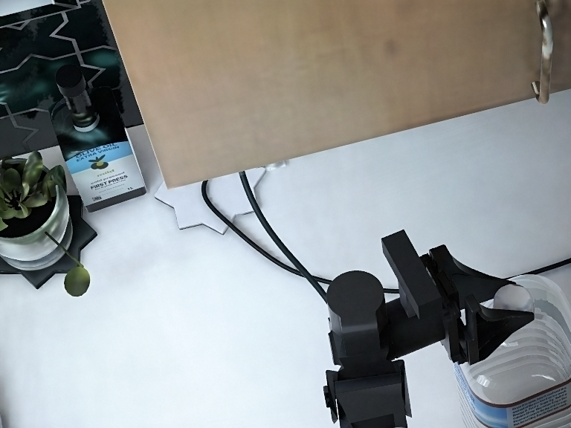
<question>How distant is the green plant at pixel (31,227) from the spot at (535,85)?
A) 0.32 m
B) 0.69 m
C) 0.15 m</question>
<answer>B</answer>
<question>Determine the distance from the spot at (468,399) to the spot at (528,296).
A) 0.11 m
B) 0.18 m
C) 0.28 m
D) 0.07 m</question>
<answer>B</answer>
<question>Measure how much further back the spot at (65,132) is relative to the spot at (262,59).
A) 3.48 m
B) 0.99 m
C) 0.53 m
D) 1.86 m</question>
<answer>C</answer>
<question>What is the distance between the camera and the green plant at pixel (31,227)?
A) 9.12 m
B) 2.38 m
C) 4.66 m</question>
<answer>B</answer>
